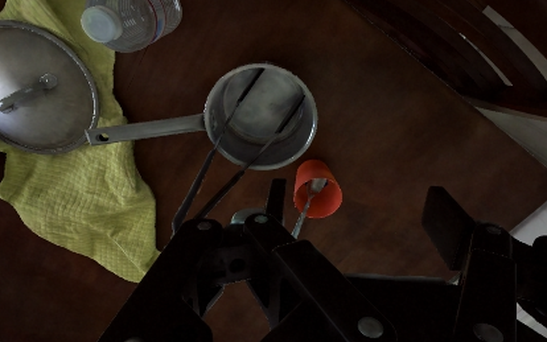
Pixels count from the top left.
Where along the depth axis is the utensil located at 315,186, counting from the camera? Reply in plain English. 22.5 inches from the camera.
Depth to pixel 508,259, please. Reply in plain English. Pixel 508,259 sits about 3.7 inches away.
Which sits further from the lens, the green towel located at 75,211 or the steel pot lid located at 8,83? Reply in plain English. The green towel is farther.
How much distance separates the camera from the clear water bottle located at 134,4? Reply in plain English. The depth is 13.5 inches.
